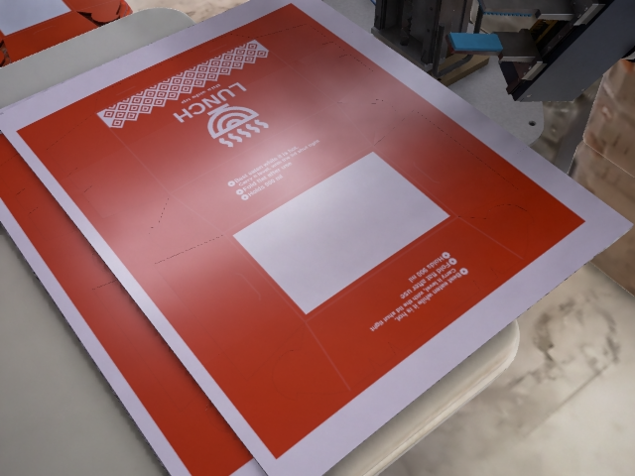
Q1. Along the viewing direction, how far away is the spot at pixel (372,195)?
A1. 25.9 inches.

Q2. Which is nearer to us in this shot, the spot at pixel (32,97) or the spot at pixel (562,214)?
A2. The spot at pixel (562,214).

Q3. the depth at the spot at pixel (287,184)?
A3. 26.2 inches.

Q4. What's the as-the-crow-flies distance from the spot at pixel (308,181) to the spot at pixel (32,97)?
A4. 12.1 inches.

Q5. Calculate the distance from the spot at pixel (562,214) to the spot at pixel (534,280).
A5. 3.1 inches.

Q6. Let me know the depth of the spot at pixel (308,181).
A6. 26.3 inches.

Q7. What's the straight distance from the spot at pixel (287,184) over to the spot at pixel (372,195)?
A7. 3.1 inches.

